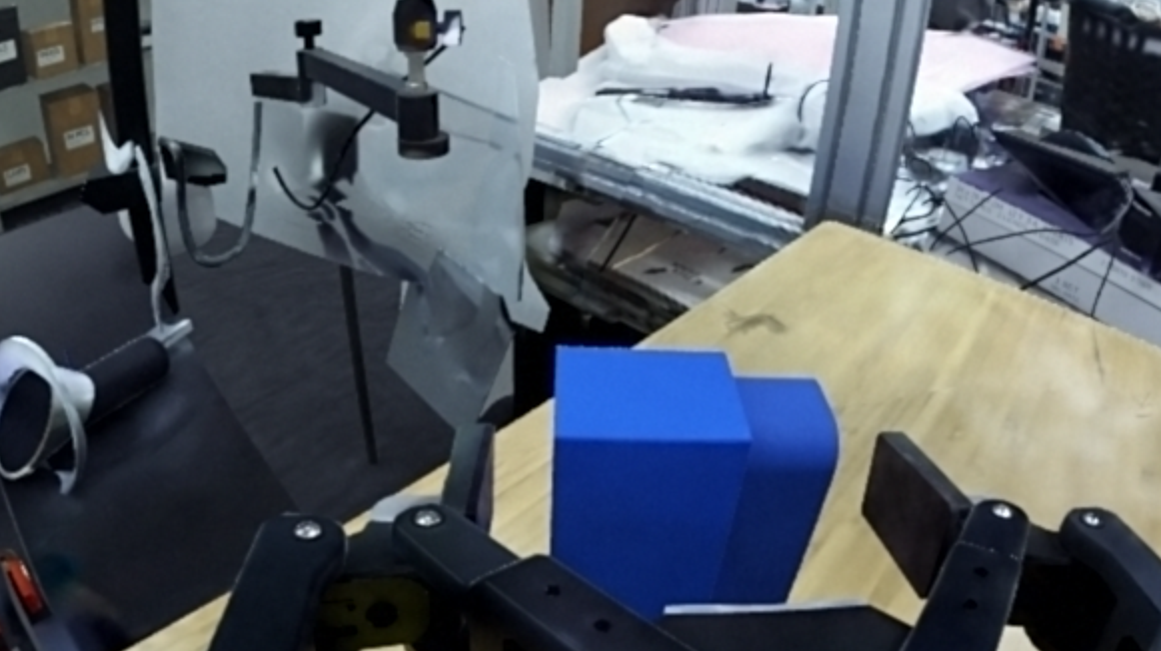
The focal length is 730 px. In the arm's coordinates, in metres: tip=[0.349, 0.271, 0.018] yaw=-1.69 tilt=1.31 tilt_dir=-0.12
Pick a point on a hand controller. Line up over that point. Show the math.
Hand controller: pixel (20, 430)
Spot straight below the gripper: (679, 468)
Offset right in the image: about -0.341 m
Offset up in the image: about 0.121 m
Image right, in the arm's axes = (cos(yaw), sin(yaw)) = (cos(-1.69), sin(-1.69)) = (-0.119, -0.993)
Image up, in the arm's axes = (-sin(yaw), cos(yaw)) = (0.993, -0.119)
Move = offset right * image right + offset up * image up = -0.341 * (-0.119, -0.993) + 0.121 * (0.993, -0.119) = (0.161, 0.324) m
New position = tip + move = (0.349, 0.271) + (0.161, 0.324) = (0.510, 0.595) m
Distance to move = sqrt(0.161^2 + 0.324^2) = 0.362 m
Already lined up (within 0.02 m)? 0.362 >= 0.02, so no
